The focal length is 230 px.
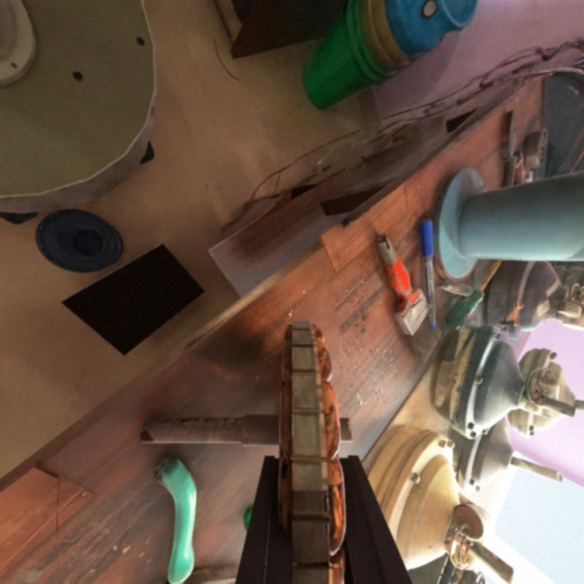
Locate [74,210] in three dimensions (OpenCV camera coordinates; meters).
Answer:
(-0.517, -0.194, 0.536)

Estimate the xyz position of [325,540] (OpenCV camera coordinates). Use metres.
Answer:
(0.010, 0.078, 0.071)

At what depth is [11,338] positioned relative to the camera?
61.9 cm

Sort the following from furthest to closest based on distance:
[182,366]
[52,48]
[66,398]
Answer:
[66,398] > [52,48] > [182,366]

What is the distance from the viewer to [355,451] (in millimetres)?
276

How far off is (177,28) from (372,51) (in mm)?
628

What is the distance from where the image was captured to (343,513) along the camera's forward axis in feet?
0.25

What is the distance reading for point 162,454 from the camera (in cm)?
15.0

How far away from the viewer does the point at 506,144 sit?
368 mm

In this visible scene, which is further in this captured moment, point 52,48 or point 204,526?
point 52,48

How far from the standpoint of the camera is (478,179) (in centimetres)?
32.3

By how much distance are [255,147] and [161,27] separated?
0.40 m

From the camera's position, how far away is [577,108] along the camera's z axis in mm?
432

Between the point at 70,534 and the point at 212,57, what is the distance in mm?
1159

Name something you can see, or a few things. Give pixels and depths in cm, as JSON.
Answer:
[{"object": "pale blue empty spool", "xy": [543, 227], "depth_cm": 23.4}, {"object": "teal handled long nose pliers", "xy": [179, 568], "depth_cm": 15.5}, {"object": "blue-grey fan motor", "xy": [474, 391], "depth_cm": 31.0}, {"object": "cream fan motor", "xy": [409, 511], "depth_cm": 25.8}, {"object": "motor core", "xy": [297, 430], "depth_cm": 8.0}]

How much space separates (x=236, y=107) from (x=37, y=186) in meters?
0.74

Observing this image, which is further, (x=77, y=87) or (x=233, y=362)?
(x=77, y=87)

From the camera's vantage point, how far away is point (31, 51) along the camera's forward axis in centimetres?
33.6
